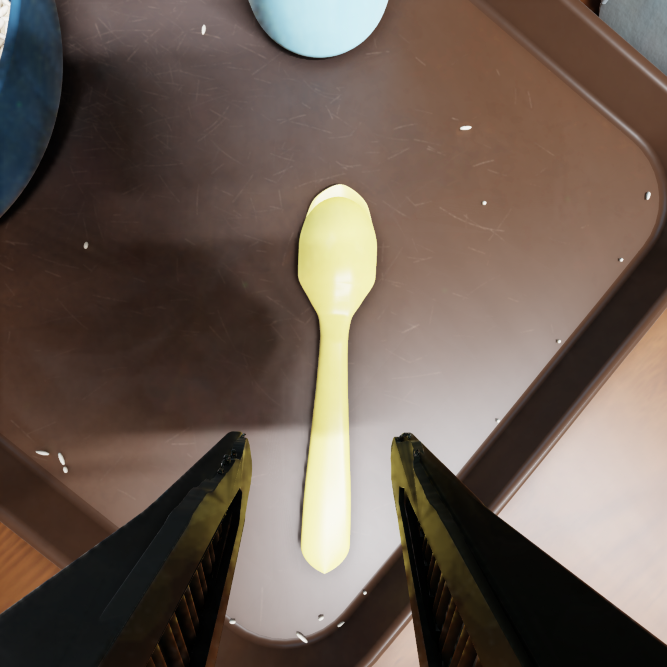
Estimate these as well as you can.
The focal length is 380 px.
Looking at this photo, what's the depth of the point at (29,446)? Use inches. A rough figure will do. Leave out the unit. 6
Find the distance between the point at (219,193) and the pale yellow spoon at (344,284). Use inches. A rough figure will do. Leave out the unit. 3
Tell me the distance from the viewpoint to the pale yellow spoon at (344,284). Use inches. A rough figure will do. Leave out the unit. 6
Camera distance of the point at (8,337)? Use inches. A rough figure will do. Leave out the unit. 6
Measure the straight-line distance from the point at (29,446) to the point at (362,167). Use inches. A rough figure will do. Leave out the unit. 7
